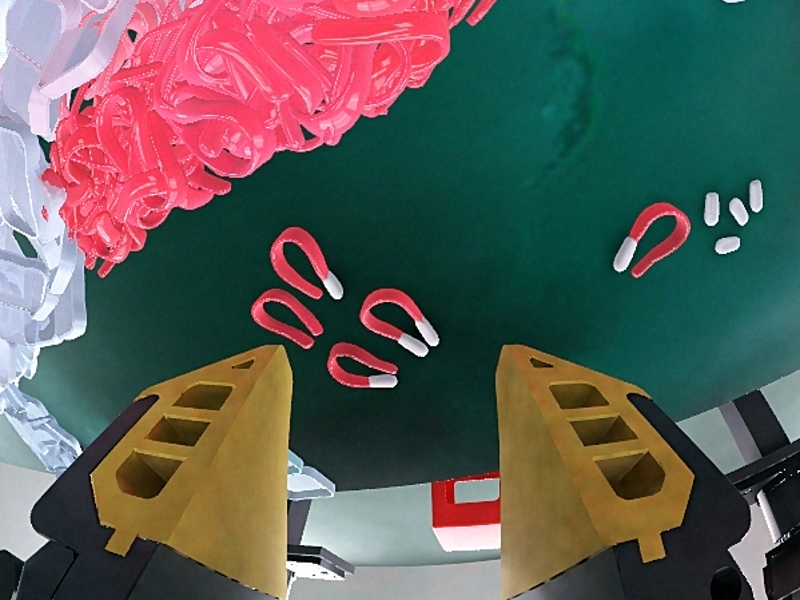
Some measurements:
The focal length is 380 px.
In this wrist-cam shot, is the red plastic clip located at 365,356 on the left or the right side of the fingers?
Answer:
Left
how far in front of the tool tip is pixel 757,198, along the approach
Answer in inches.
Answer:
2.3 inches
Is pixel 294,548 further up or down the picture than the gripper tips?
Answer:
Down
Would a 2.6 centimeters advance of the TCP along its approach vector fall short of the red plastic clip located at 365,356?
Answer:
Yes
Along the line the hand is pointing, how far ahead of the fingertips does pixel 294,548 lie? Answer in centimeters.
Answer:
3.2 centimeters
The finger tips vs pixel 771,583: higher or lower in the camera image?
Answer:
Higher
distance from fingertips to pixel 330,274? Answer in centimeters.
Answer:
7.7 centimeters
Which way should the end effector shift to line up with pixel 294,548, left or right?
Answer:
Left
